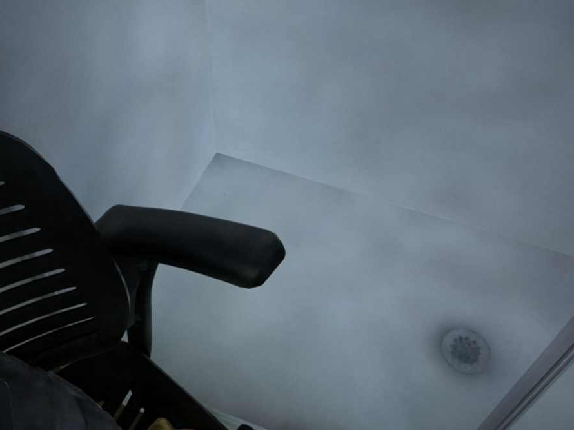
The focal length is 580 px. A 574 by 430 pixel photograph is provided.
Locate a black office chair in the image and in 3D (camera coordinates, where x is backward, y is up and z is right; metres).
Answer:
(109, 256), at (-0.538, -0.040, -0.167)

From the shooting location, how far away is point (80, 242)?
505 millimetres

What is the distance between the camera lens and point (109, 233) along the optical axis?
0.56 m

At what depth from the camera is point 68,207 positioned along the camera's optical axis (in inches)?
19.00

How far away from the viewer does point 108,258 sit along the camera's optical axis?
1.759 ft

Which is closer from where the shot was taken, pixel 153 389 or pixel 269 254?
pixel 269 254

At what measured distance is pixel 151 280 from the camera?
0.62 meters

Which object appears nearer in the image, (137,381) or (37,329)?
(37,329)

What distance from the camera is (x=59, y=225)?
0.48 meters

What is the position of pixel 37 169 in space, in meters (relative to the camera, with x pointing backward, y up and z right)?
(-0.458, 0.037, -0.200)

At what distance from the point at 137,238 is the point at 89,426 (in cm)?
19.8

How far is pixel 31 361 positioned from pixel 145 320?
131 mm

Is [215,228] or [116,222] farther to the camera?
[116,222]

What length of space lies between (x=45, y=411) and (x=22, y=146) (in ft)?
0.81

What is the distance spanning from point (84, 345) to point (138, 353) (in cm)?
12.0

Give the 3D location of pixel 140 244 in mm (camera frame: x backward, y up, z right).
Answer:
(-523, -27, -134)

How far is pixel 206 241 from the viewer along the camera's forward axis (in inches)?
18.88

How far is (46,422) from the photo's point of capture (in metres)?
0.52
